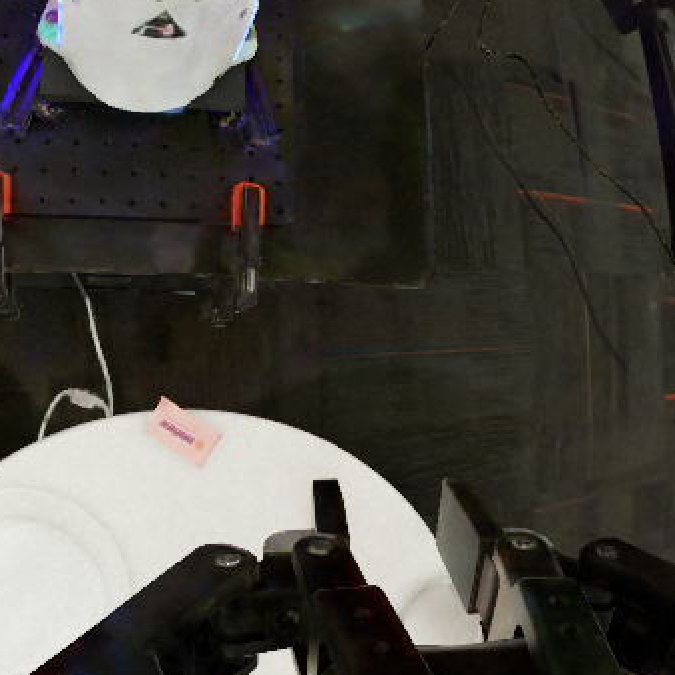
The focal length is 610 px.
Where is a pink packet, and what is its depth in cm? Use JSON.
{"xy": [172, 417], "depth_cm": 51.1}
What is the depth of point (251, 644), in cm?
11.3
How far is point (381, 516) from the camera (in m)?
0.581
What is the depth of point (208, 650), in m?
0.117
